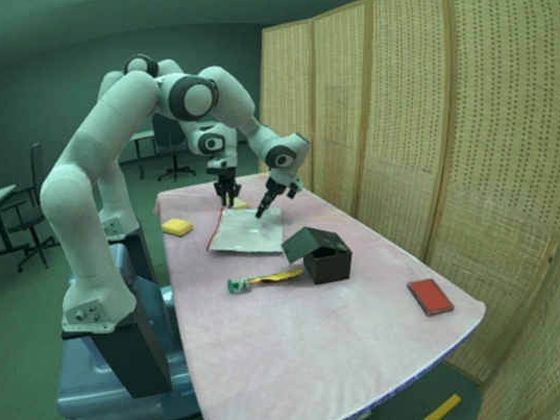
Operator: Find the depth of the mesh pouch seen at (249, 231). Answer in inches. Round it.
Robot: 38 in
Operator: What's the depth to the black box seen at (319, 252)? Answer in inches. Round it.
Robot: 32 in
Operator: what's the gap in depth from pixel (74, 235) to pixel (320, 214)
Answer in inches. Round it.
Robot: 26 in
Operator: Depth reading at the yellow sponge seen at (175, 228)? Answer in inches. Round it.
Robot: 38 in
Operator: Measure how far the black box seen at (319, 252) and the mesh pouch seen at (249, 231) are from each other. Answer in inches. Round it.
Robot: 11 in
Operator: Based on this photo, what's the distance between the yellow sponge seen at (175, 228) and pixel (74, 235)? Answer in inches. Round it.
Robot: 20 in
Operator: quick check: pixel (310, 203) or pixel (87, 410) closer to cam?
Robot: pixel (87, 410)
